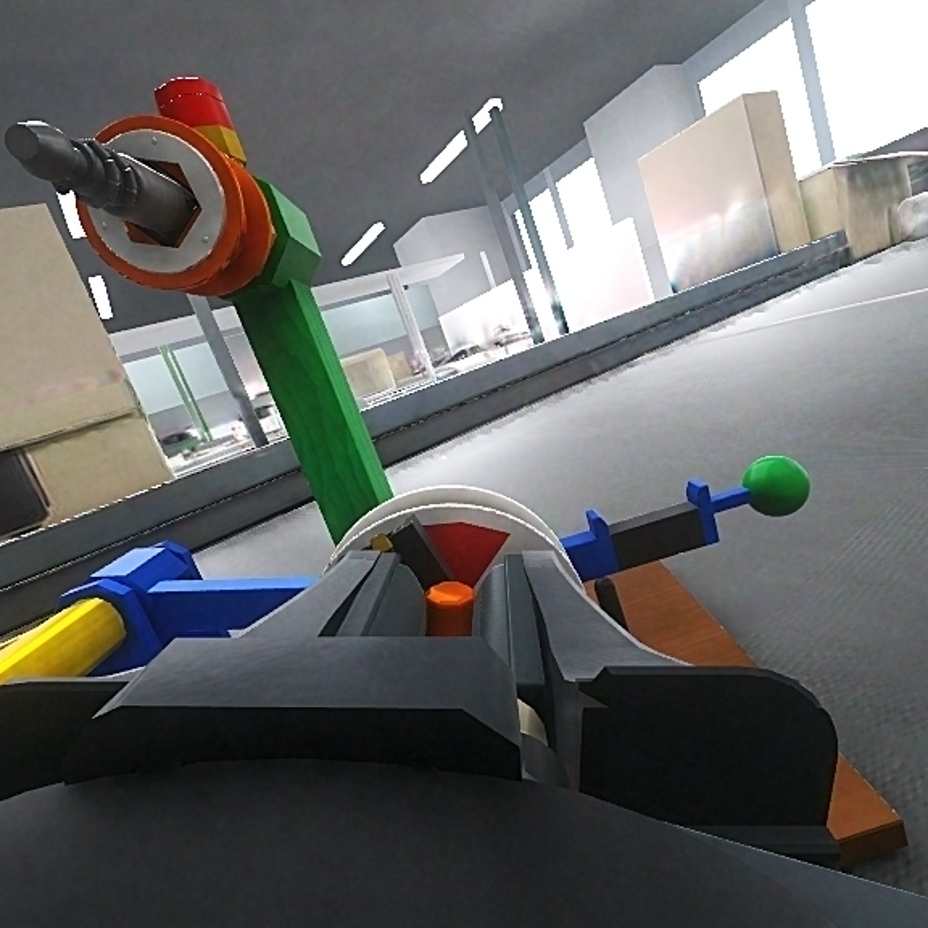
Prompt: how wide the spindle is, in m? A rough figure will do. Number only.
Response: 0.01

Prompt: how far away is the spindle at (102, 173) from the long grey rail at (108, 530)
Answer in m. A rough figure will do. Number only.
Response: 0.62

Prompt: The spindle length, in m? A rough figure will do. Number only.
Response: 0.04

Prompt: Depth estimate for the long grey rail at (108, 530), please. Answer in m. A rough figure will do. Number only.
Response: 0.59

